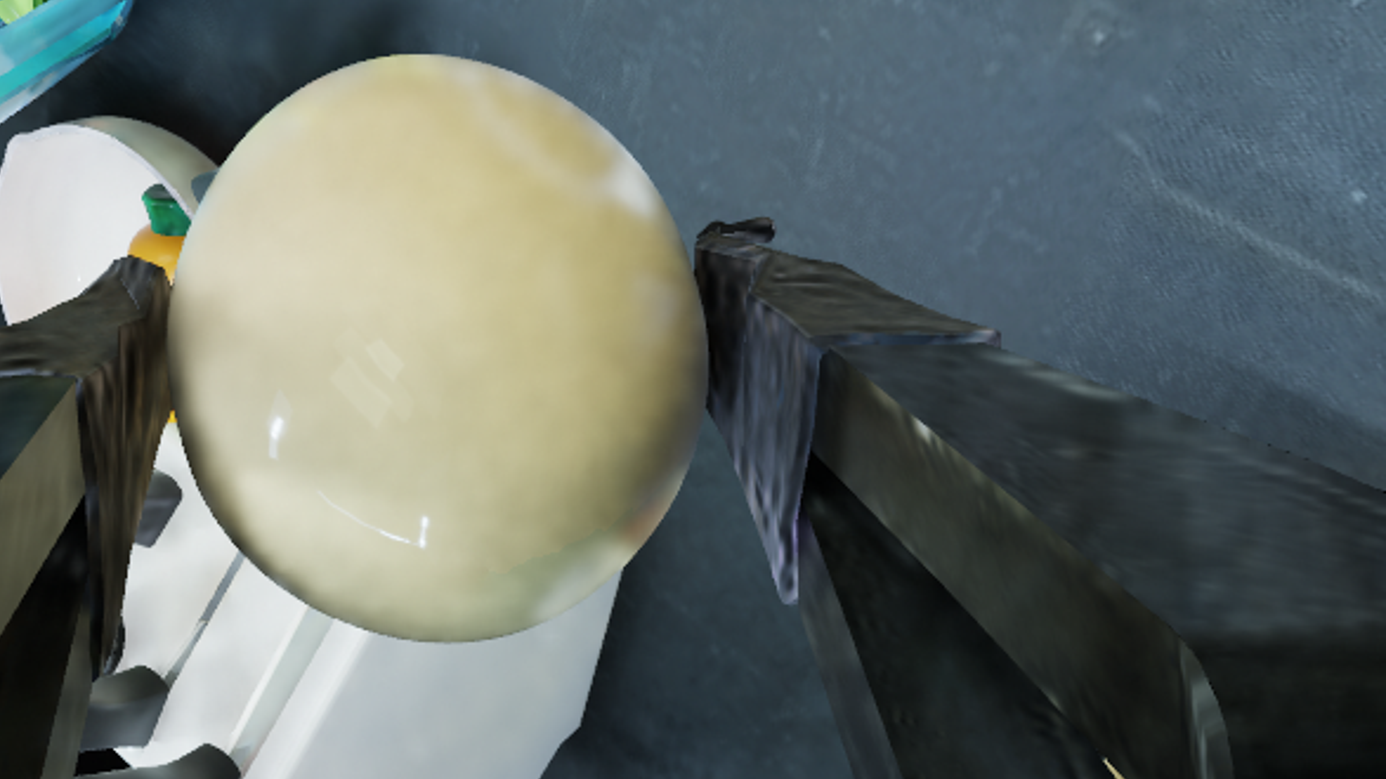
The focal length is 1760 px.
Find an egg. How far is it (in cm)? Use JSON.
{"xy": [402, 352], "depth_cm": 11.8}
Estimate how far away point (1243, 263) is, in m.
0.322
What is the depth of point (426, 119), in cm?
13.0
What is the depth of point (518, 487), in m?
0.117
